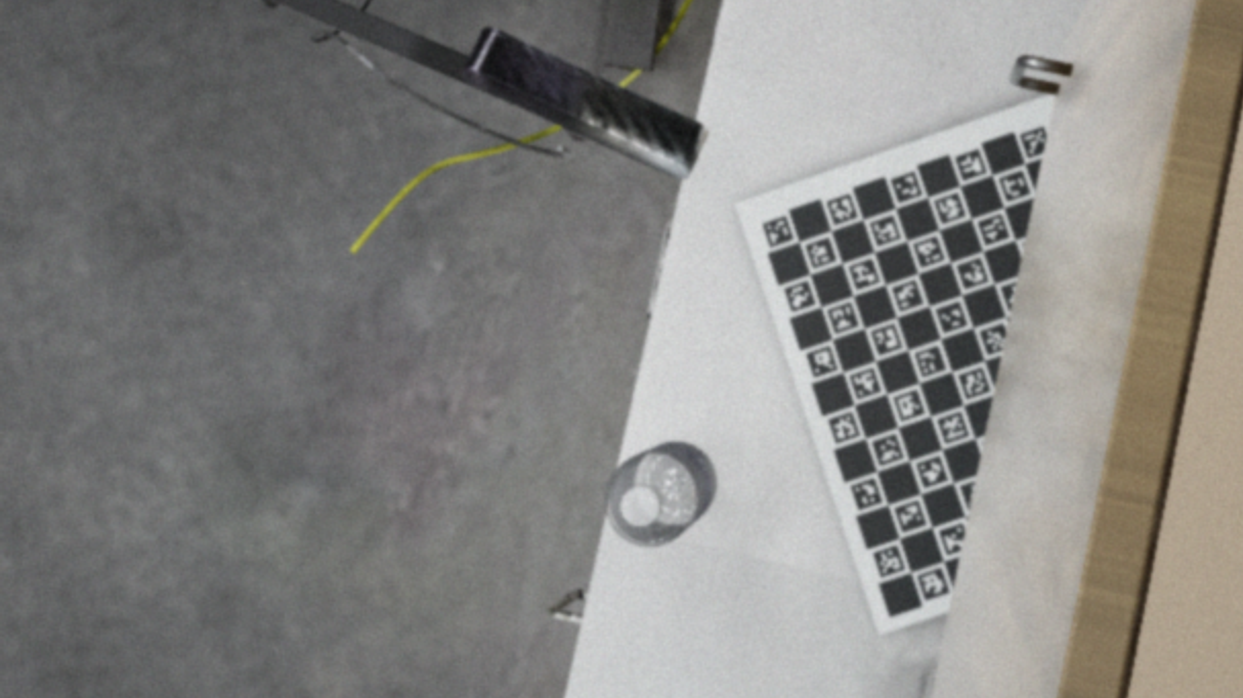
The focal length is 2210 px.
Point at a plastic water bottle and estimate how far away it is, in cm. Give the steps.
Location: (662, 469)
Opposite edges: (640, 452), (681, 533)
Size in pixels = √((681 - 640)² + (533 - 452)²) = 91 px
Physical size ≈ 7.0 cm
Depth = focal length × physical size / size in pixels = 2210 × 7.0 / 91 = 170.0 cm
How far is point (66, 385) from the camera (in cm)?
284.1
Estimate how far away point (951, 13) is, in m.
1.984
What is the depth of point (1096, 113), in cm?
105.6
